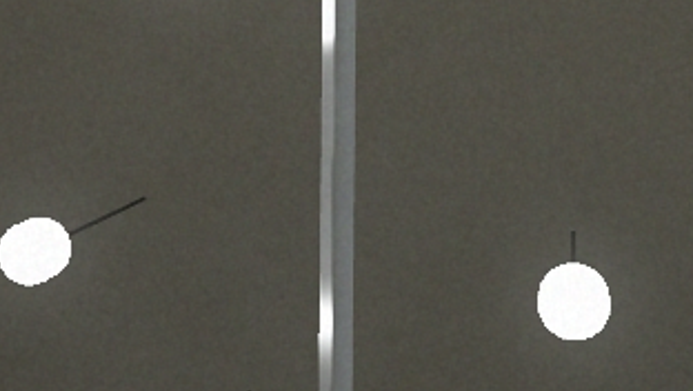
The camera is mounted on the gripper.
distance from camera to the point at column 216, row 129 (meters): 1.99
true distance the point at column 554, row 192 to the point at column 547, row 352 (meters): 0.27
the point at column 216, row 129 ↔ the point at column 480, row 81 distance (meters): 0.48
